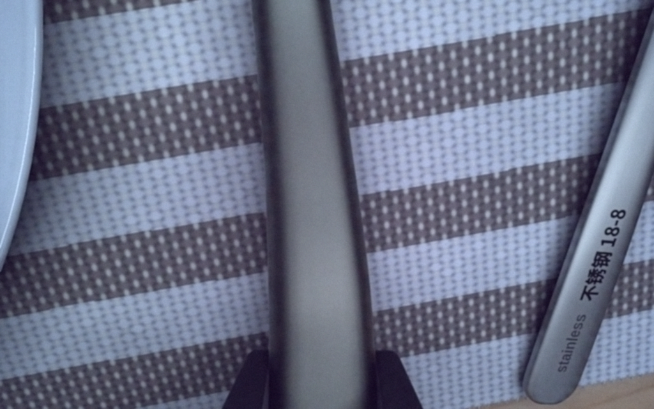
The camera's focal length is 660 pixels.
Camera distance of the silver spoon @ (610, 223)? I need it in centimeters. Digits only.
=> 11.1
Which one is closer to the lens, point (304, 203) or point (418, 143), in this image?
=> point (304, 203)
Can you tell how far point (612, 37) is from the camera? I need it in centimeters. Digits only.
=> 10.7
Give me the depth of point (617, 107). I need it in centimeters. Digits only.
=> 11.1
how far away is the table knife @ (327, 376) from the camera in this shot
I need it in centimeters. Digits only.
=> 9.5
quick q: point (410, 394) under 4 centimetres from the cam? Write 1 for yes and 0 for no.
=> 0
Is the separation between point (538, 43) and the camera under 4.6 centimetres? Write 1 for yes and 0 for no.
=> 0
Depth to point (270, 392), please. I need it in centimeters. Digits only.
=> 9.8
